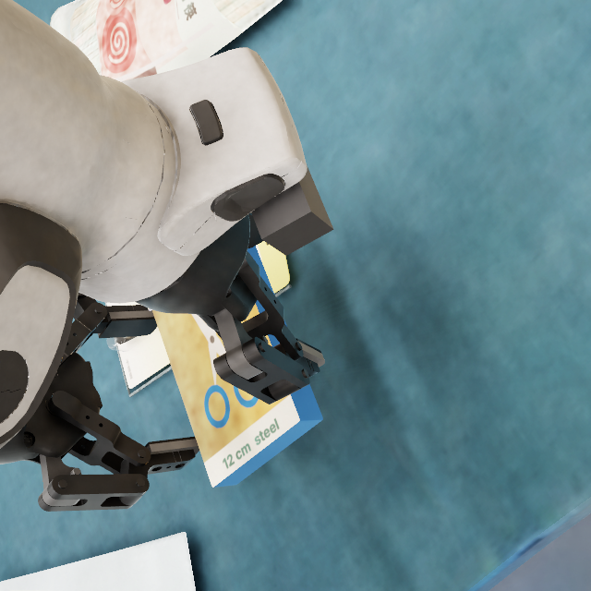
Q: How far back from the lens is the point at (338, 256)? Use centimetres. No need to be exact. Don't use digits.
A: seventy-one centimetres
Q: How far back from the lens is the point at (103, 6)? Use centimetres. No need to be exact. Don't use digits.
A: eighty-five centimetres
Q: How far back from the lens is the point at (580, 223)? Use centimetres. No need to be exact. Don't use digits.
A: sixty centimetres
Q: How far back from the lens is the point at (548, 434)? Use centimetres. No need to be exact. Don't use digits.
A: sixty centimetres
Q: How far back from the lens is the point at (414, 301)? Use centimetres. No need to be exact. Don't use digits.
A: sixty-seven centimetres
Q: How far back from the lens is the point at (308, 43)? Use centimetres. No need to be exact. Don't use digits.
A: seventy-four centimetres
Q: Depth to the point at (165, 425), please. Use centimetres. No need to be exact. Don't use digits.
A: eighty-one centimetres
Q: How far is the point at (580, 223) away from the point at (165, 425)? Use centimetres. No need to be exact. Don't use digits.
A: thirty-six centimetres
